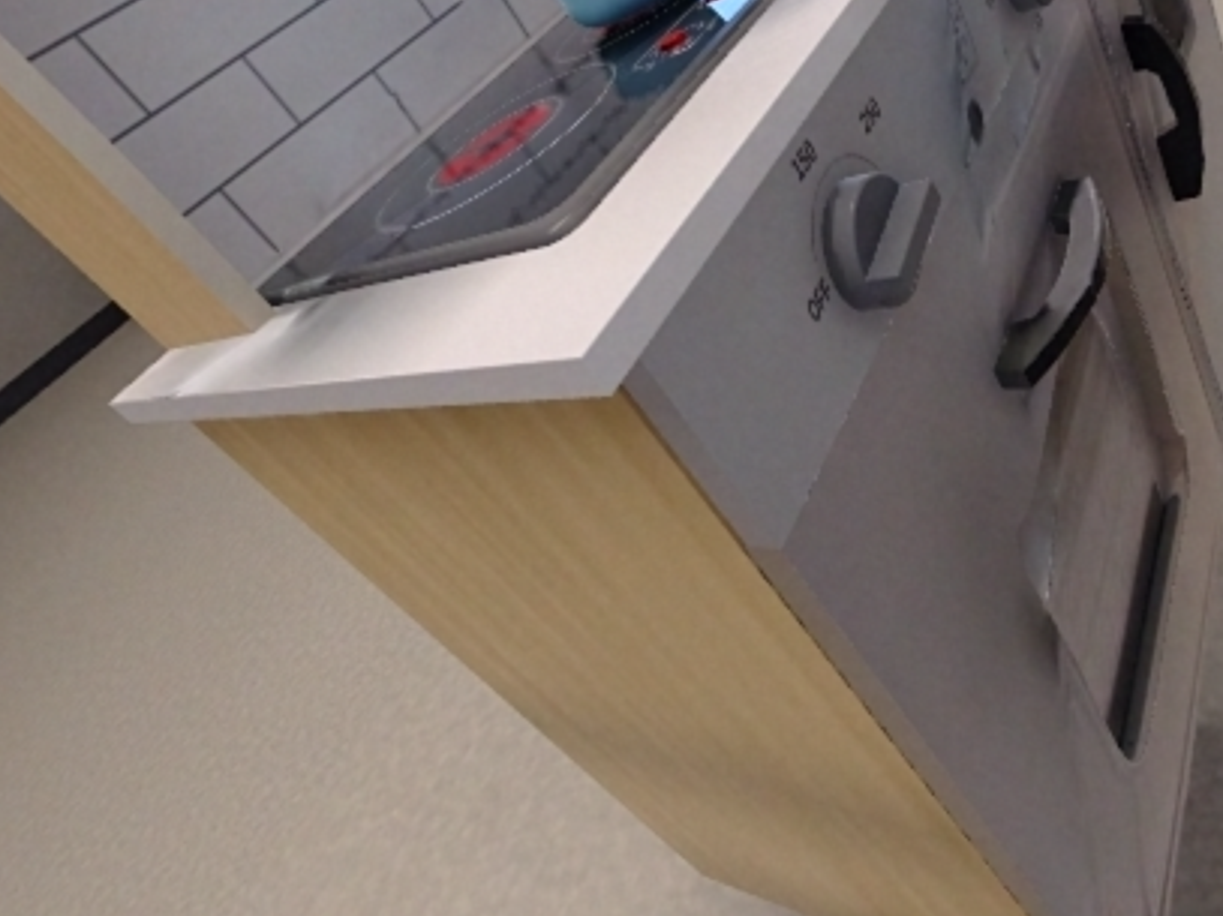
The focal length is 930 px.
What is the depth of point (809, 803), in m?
0.375
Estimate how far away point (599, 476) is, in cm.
25.0
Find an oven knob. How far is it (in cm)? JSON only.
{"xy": [887, 214], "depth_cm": 26.9}
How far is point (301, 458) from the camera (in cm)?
34.6
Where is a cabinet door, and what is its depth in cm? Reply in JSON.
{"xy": [1215, 181], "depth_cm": 64.7}
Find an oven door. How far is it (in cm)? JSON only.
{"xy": [975, 494], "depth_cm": 32.1}
